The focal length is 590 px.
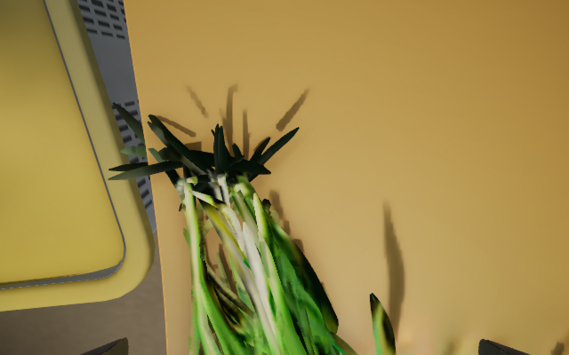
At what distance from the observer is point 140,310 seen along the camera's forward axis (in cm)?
101.2

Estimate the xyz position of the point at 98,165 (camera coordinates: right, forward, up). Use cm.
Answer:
(-18.8, 59.2, 1.2)

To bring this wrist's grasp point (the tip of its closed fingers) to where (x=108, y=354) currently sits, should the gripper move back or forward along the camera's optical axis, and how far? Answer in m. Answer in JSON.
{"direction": "back", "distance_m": 0.031}

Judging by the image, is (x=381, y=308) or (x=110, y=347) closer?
(x=110, y=347)

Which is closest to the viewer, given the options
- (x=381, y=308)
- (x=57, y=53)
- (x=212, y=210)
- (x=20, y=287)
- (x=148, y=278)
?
(x=381, y=308)

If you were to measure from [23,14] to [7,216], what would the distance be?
0.207 meters

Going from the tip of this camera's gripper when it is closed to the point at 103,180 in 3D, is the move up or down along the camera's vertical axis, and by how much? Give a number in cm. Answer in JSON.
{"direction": "up", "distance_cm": 4.5}

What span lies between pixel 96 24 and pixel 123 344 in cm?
58.0

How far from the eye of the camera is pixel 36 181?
0.604 meters

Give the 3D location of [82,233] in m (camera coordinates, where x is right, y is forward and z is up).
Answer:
(-0.210, 0.610, -0.059)

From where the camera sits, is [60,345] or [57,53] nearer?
[57,53]

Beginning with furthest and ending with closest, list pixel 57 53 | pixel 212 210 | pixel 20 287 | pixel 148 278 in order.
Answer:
pixel 148 278 → pixel 20 287 → pixel 57 53 → pixel 212 210

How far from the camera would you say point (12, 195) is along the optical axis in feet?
2.002

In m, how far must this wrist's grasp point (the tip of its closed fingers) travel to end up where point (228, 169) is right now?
0.141

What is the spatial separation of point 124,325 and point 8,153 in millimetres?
505

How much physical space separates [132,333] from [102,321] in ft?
0.189

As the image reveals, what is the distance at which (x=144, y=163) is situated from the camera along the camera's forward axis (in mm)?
354

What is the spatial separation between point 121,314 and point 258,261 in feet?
2.628

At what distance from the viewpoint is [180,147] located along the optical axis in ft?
0.972

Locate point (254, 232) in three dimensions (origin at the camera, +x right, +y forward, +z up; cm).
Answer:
(-1.6, 30.7, -2.9)

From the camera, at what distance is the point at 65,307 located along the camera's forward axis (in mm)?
1034

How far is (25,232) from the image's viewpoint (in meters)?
0.615

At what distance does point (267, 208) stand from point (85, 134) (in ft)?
1.122

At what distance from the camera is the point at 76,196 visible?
1.982 feet

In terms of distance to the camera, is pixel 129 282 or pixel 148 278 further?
pixel 148 278

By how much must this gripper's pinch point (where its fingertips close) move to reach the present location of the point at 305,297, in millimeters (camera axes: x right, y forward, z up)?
(6, 127, -15)

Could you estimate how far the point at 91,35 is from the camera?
0.650 m
